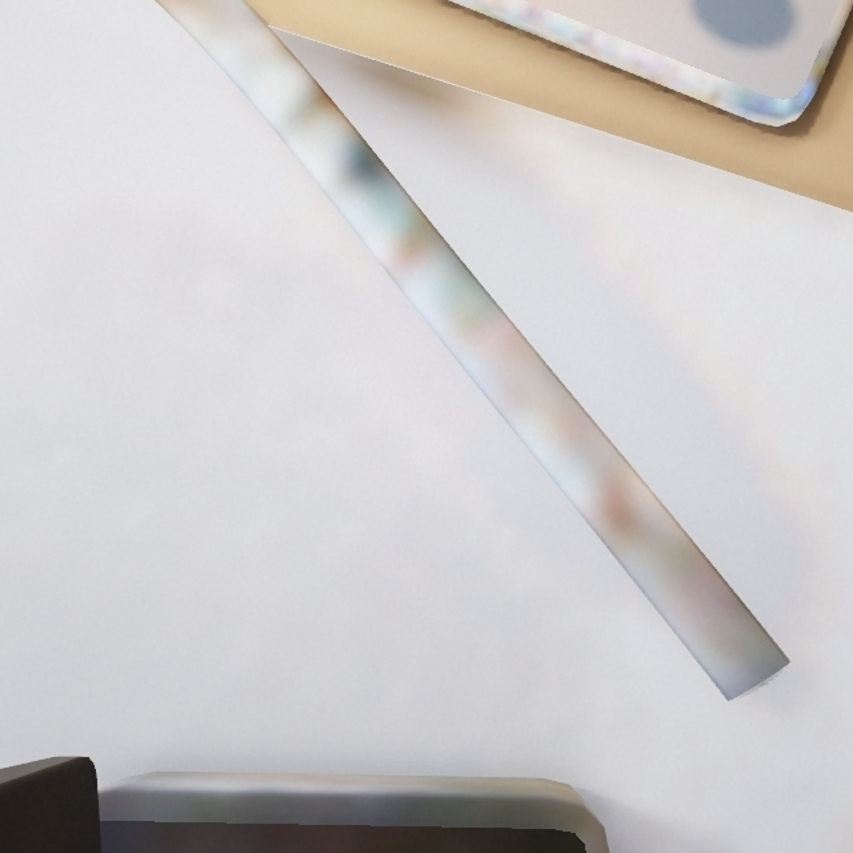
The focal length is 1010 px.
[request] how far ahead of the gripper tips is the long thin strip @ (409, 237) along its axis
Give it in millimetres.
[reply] 72 mm
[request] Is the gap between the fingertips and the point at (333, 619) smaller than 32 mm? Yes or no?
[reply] no
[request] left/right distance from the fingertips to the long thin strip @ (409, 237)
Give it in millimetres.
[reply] left 13 mm
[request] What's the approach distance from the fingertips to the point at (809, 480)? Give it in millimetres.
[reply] 61 mm
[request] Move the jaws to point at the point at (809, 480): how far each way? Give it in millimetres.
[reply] right 39 mm and up 12 mm
